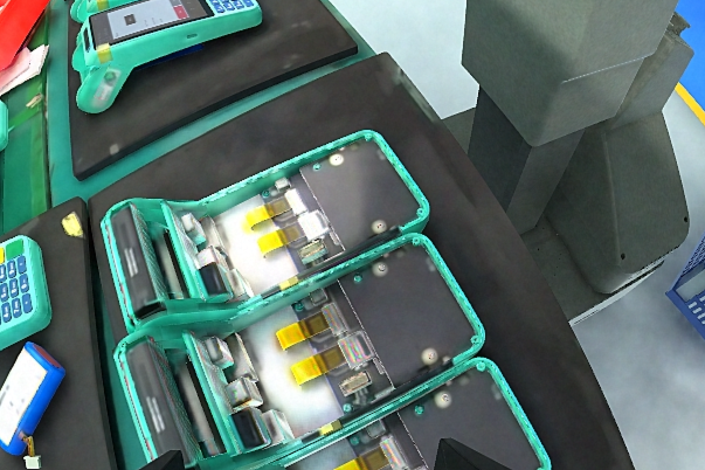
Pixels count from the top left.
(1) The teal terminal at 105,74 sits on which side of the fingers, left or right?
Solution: left
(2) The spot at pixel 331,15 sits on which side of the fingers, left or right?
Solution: right
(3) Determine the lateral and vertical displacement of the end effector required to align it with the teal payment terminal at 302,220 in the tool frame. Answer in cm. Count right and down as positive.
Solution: -0.2, -2.9
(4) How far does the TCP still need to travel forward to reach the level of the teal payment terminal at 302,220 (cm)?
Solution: 17.6
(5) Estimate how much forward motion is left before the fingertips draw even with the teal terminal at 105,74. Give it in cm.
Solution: 27.4
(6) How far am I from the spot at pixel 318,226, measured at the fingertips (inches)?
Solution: 6.8
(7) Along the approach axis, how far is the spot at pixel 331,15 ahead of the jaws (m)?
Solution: 0.308
